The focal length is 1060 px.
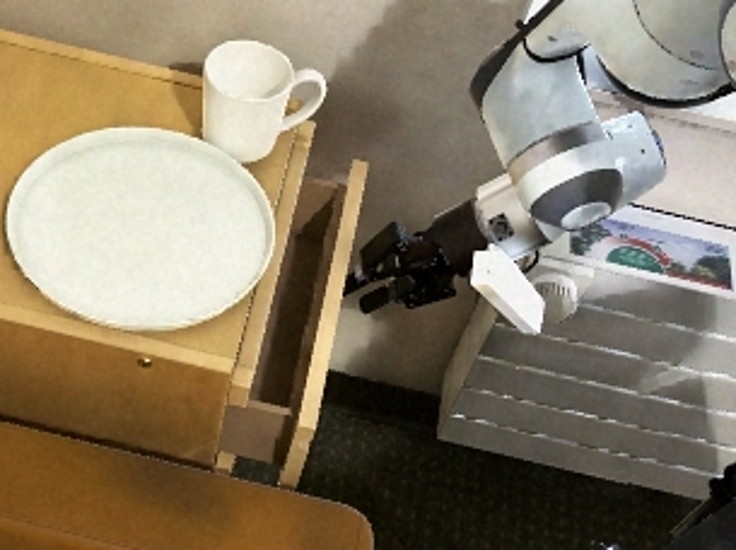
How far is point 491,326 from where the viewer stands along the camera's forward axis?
143.8 centimetres

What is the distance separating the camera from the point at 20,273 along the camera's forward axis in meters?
0.987

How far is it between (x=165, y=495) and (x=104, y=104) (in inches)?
18.51

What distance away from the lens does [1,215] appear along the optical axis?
1.028 m

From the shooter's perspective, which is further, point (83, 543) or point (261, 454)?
point (261, 454)

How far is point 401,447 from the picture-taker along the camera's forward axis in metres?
1.807

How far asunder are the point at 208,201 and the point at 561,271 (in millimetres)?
465

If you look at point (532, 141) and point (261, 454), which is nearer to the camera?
point (532, 141)

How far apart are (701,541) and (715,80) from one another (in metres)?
0.401

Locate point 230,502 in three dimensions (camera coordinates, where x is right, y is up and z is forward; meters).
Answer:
(-0.121, -0.202, 0.915)

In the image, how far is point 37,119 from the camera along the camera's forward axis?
1.123m

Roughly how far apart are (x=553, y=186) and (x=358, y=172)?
0.323 metres

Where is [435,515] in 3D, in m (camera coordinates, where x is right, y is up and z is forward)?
(0.110, -0.396, 1.736)

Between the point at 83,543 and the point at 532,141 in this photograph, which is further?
the point at 532,141

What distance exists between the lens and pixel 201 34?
130.0cm

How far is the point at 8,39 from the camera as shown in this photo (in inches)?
46.84

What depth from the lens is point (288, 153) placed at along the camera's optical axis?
1.170 meters
